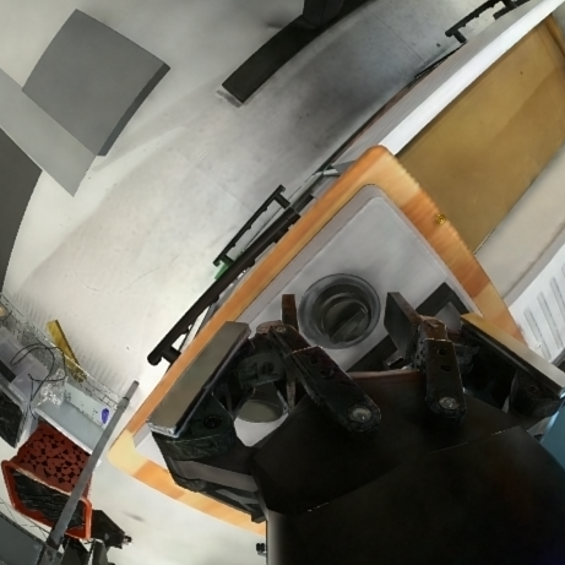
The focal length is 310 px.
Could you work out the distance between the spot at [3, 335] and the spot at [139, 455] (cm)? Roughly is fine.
87cm.
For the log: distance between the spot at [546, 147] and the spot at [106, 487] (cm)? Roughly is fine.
204cm.
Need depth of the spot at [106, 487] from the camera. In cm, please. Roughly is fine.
120cm.
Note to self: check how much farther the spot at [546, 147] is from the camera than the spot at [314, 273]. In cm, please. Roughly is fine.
6cm.
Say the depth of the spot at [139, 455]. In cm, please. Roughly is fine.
26cm.
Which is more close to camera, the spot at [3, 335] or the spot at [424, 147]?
The spot at [424, 147].
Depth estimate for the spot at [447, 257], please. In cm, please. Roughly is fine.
18cm.
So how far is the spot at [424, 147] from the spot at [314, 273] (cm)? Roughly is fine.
17cm.
